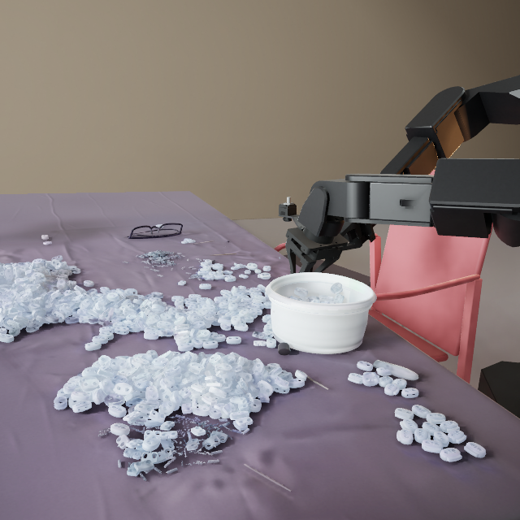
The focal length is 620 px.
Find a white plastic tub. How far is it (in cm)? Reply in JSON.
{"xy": [327, 335], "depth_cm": 88.8}
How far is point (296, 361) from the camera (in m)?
0.88
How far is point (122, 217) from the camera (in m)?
1.71
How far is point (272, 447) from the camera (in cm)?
66.6
